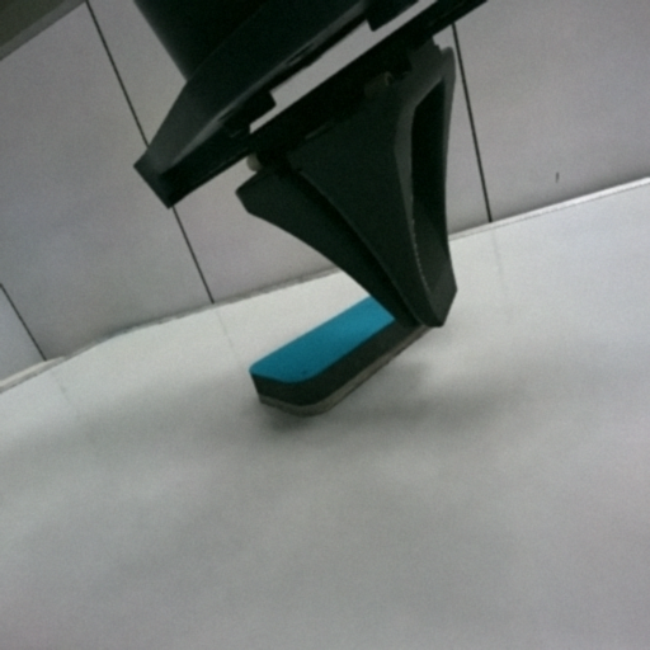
Q: Q: distance between the blue rounded slab at (338, 347) and the spot at (133, 462)? No need to be exact. Say it as you would aloud.
A: ten centimetres
Q: Which lies at the greater depth: the spot at (420, 378) or the spot at (401, 335)?
A: the spot at (401, 335)
Q: What's the range from the camera to the spot at (193, 34)? No need to be exact. Say it as you would aloud.
A: seven centimetres
Q: Work out how far the blue rounded slab at (338, 347) is from the camera's viewpoint. No need to be exact. Say it as you would aloud.
A: sixteen centimetres
